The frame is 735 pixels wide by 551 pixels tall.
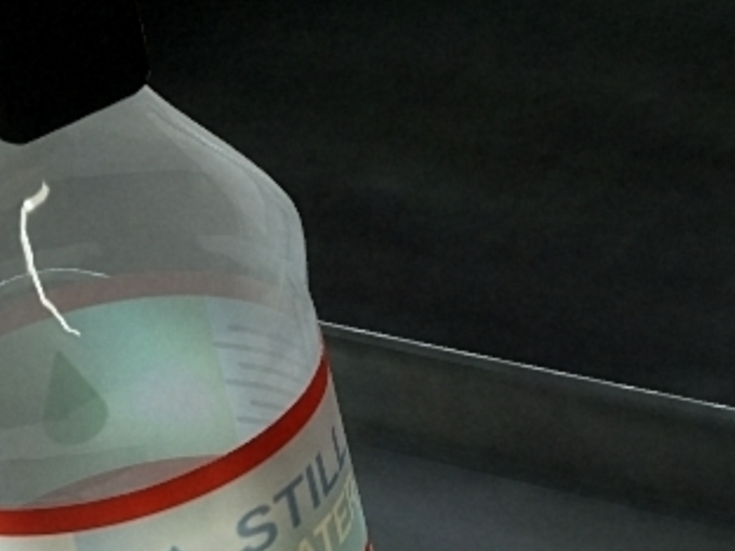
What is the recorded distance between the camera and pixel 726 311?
2.408 m

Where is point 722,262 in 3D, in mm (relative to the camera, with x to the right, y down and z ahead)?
(192, -7, 2454)

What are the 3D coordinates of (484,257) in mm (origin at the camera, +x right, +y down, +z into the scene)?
(65, -10, 2510)

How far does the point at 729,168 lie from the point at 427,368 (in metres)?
1.649

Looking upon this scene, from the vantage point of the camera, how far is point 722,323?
7.869 ft

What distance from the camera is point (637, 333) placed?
7.898 ft

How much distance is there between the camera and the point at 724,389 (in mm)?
2341

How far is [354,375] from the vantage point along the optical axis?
921mm

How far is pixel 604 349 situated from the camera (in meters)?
2.399

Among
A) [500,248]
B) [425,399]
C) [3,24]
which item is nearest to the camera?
[3,24]

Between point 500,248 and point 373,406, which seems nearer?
point 373,406

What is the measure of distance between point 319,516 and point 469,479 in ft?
1.097

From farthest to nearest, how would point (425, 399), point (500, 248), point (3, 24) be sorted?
point (500, 248)
point (425, 399)
point (3, 24)

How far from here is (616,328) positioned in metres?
2.416

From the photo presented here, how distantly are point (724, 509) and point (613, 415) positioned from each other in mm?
29

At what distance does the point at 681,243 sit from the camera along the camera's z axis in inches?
97.65

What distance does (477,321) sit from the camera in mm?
2451

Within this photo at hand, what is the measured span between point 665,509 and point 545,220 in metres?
1.653

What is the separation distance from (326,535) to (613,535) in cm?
30.8

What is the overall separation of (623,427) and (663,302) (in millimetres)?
1551

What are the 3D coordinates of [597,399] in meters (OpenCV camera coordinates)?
(0.045, 0.024, 0.883)
